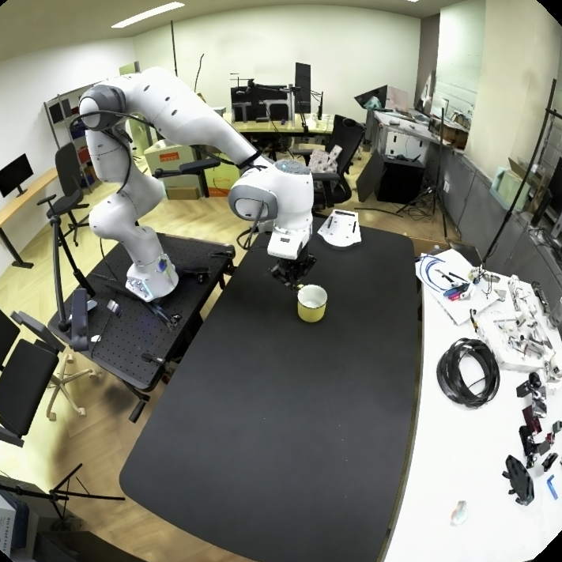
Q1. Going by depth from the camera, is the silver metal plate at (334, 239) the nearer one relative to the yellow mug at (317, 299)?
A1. No.

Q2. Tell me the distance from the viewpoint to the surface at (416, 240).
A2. Approximately 1.489 metres.

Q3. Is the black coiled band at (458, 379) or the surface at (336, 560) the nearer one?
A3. The surface at (336, 560).

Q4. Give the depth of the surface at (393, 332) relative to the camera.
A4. Approximately 0.796 metres.

